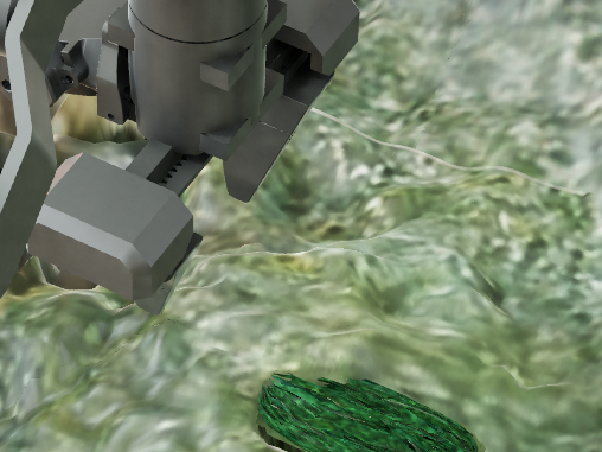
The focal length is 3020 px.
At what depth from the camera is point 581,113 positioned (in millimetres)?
1624

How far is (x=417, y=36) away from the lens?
66.25 inches

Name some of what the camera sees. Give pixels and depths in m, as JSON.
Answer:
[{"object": "dark green seaweed handful", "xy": [396, 450], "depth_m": 1.408}]

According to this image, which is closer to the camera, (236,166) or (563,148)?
(236,166)

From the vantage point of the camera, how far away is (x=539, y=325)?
1543 millimetres

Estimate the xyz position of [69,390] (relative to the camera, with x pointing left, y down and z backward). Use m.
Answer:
(0.111, 0.079, -1.443)

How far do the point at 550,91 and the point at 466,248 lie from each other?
0.121 metres

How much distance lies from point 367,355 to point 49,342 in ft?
0.503

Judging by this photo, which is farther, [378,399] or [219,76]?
[378,399]

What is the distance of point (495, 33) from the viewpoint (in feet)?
5.445

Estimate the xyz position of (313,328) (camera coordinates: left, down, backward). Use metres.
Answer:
(-0.006, 0.049, -1.457)

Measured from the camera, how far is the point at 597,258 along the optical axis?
62.30 inches

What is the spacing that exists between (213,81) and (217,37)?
0.021 m

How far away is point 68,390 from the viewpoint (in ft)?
4.735

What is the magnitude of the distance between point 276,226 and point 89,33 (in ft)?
1.105

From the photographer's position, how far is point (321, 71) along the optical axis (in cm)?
130.8

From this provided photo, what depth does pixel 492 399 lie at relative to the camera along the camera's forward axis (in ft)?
4.852

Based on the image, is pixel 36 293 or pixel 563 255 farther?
pixel 563 255
